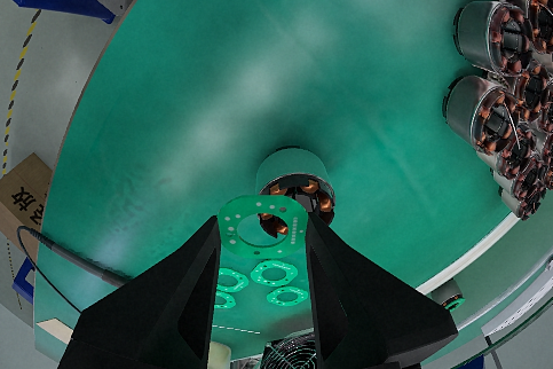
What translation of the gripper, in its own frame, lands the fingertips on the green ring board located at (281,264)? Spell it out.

Right seventeen millimetres, down one hundred two millimetres and forward fifty-two millimetres.

